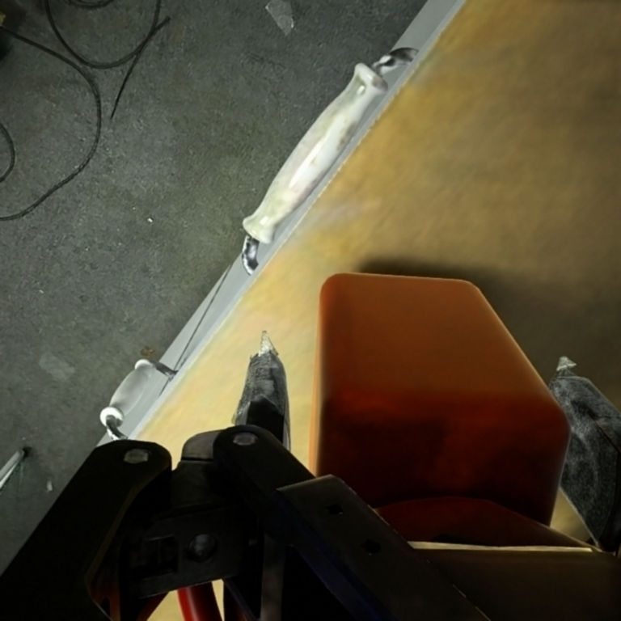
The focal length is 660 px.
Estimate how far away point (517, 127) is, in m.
0.232
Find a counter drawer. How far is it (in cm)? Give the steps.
Position in the image: (327, 148)
Endpoints: (241, 252), (393, 50)
Size in pixels = √((393 - 241)² + (252 - 50)²) = 253 px
True size ≈ 12.3 cm
Depth = focal length · true size / size in pixels = 660 · 12.3 / 253 = 32.1 cm
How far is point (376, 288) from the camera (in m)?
0.209
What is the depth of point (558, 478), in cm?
14.5
